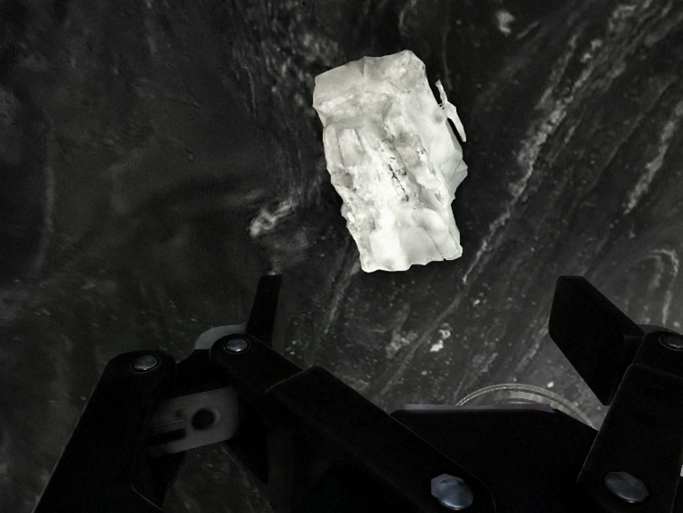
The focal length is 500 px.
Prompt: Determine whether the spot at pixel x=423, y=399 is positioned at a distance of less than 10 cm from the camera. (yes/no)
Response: no

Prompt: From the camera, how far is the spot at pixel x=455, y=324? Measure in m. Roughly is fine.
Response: 0.29

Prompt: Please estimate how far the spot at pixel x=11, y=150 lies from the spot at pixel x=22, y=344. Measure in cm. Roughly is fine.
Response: 15

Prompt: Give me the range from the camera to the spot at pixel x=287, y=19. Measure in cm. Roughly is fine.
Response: 29

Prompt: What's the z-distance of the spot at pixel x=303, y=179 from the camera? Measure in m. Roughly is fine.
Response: 0.30

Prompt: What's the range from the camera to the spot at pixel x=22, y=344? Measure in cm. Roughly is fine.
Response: 40

